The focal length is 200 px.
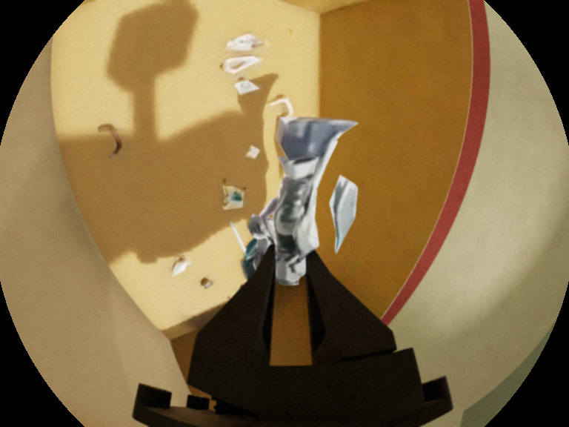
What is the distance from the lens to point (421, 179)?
100 mm

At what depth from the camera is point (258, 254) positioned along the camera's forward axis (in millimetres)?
172

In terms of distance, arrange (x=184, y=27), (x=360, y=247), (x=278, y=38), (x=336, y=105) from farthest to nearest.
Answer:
(x=360, y=247) → (x=336, y=105) → (x=278, y=38) → (x=184, y=27)

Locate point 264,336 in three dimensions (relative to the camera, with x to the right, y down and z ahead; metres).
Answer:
(-0.011, 0.066, 0.094)

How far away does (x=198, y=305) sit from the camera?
16.9 cm

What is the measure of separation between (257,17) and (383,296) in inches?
9.24

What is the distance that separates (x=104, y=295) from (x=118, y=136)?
94 mm

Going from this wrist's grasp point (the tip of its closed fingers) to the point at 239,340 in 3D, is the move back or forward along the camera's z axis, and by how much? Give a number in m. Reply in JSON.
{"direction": "back", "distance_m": 0.073}

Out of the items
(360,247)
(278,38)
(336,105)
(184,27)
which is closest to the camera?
(184,27)

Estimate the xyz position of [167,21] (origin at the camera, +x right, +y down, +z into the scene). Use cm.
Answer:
(-6.4, -10.5, 6.0)

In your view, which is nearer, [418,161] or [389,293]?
[418,161]

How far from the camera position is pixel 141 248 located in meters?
0.114

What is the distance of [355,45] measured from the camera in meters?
0.098

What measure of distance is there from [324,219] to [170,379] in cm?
20.5

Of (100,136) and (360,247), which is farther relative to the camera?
(360,247)

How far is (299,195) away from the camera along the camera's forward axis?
94 millimetres

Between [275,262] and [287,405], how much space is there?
0.298 feet

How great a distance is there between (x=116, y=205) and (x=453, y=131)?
196mm

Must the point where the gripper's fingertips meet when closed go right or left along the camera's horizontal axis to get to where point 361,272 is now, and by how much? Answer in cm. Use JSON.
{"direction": "right", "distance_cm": 6.5}

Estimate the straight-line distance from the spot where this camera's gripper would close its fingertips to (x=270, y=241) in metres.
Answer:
0.056

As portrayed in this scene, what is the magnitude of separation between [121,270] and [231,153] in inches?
4.65

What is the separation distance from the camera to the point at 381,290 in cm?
15.1

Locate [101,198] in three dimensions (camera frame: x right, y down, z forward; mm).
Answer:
(-108, -9, 84)

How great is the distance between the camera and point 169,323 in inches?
6.11

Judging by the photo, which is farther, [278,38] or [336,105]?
[336,105]

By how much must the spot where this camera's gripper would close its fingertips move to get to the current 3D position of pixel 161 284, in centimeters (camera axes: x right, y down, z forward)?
(-10.3, 3.4, 1.1)
